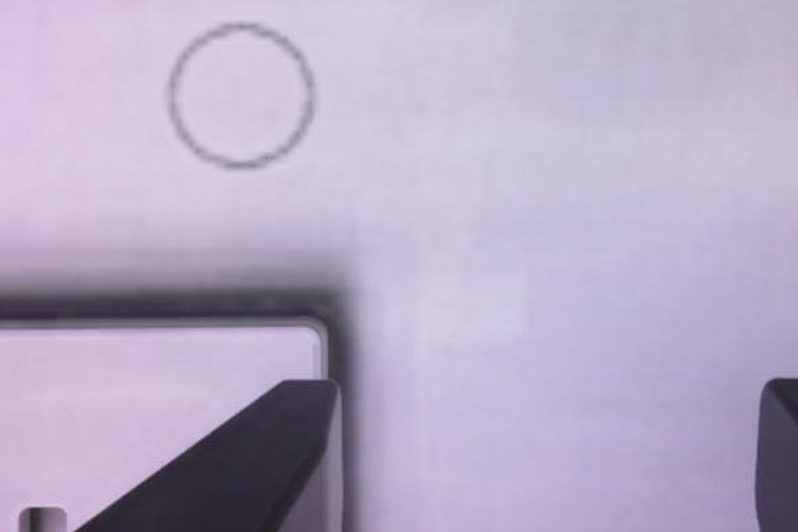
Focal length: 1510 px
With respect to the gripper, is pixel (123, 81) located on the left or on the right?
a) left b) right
a
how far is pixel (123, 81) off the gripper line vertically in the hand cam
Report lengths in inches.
Up 0.5 in
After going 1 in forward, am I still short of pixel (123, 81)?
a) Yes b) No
a
